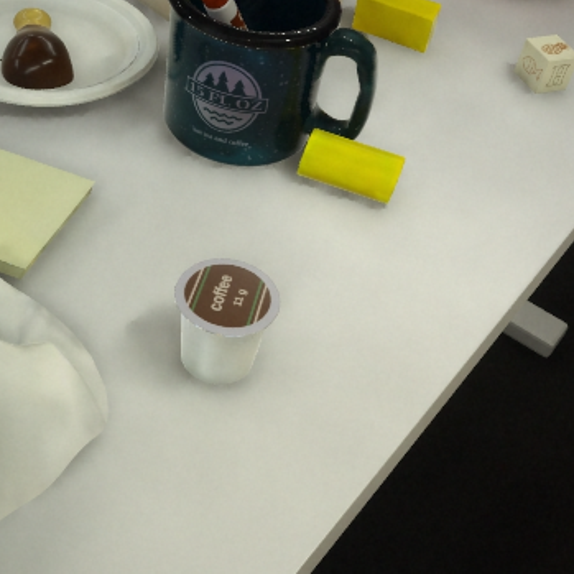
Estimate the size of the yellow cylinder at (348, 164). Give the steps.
Actual size ≈ 5.9 cm
Edges: (304, 150), (397, 181)
Size in the image = √((397 − 304)² + (181 − 150)²) = 98 px
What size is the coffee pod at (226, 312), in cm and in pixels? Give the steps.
Actual size ≈ 6.2 cm
Edges: (226, 258), (226, 384)
Size in the image = 384 − 258 = 126 px
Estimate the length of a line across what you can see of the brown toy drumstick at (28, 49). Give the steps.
Actual size ≈ 3.8 cm
Edges: (4, 49), (67, 49)
Size in the image = 67 − 4 = 63 px
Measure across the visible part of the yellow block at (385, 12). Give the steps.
Actual size ≈ 6.1 cm
Edges: (357, 2), (434, 29)
Size in the image = √((434 − 357)² + (29 − 2)²) = 82 px
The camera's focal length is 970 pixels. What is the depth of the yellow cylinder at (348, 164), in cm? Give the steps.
Distance from the camera = focal length × actual size ÷ size in the image = 970 × 5.9 ÷ 98 = 58.4 cm
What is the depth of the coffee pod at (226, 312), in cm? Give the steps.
Distance from the camera = focal length × actual size ÷ size in the image = 970 × 6.2 ÷ 126 = 47.7 cm
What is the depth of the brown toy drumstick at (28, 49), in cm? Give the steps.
Distance from the camera = focal length × actual size ÷ size in the image = 970 × 3.8 ÷ 63 = 58.5 cm
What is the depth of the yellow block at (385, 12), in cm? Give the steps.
Distance from the camera = focal length × actual size ÷ size in the image = 970 × 6.1 ÷ 82 = 72.2 cm
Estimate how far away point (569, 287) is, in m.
1.763
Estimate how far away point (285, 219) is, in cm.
57.4
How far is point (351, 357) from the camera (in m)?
0.507
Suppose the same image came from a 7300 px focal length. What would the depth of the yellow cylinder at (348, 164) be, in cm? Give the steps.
Distance from the camera = focal length × actual size ÷ size in the image = 7300 × 5.9 ÷ 98 = 439.5 cm
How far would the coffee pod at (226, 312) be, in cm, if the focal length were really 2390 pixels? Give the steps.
Distance from the camera = focal length × actual size ÷ size in the image = 2390 × 6.2 ÷ 126 = 117.6 cm
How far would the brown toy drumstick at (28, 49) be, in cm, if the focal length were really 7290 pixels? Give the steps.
Distance from the camera = focal length × actual size ÷ size in the image = 7290 × 3.8 ÷ 63 = 439.7 cm
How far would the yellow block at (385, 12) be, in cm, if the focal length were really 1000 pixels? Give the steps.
Distance from the camera = focal length × actual size ÷ size in the image = 1000 × 6.1 ÷ 82 = 74.4 cm
